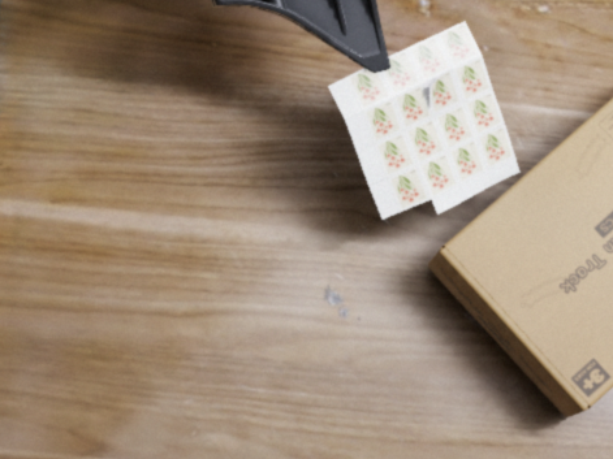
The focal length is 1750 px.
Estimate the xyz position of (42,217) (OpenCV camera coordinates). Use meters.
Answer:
(-0.186, -0.008, 1.229)

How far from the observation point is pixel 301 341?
1219 mm

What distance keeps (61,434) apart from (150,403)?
64 mm

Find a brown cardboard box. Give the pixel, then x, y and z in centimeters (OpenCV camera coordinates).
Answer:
(590,304), at (18.8, 5.0, 115.9)

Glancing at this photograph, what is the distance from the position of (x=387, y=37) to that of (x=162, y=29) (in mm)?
163

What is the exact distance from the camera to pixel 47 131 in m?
1.242

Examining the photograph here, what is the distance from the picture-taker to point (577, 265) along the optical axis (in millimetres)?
1163

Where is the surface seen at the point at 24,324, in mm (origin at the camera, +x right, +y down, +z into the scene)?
(-196, 66, 1214)

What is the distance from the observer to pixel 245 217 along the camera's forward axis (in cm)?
123.5

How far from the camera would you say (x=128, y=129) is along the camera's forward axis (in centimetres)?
124.4

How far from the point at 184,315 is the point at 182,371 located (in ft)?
0.128

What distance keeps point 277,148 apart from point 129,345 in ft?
0.573

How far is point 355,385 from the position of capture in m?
1.214

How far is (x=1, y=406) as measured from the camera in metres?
1.202

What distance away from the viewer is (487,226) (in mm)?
1167
